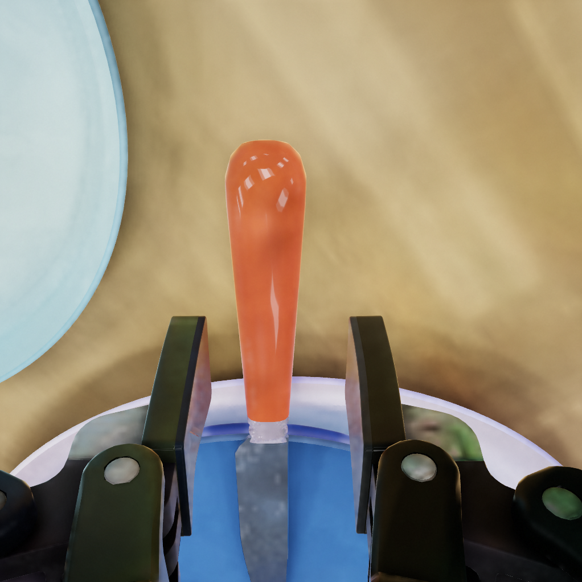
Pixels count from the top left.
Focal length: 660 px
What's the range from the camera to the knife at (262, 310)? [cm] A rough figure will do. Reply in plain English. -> The depth is 16 cm.
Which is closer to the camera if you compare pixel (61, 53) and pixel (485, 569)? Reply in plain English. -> Pixel (485, 569) is closer.
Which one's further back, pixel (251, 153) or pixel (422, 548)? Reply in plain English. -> Pixel (251, 153) is more distant.
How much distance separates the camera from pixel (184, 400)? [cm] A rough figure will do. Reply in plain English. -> 11 cm or so.
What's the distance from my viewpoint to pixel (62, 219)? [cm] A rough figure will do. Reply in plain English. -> Depth: 18 cm.
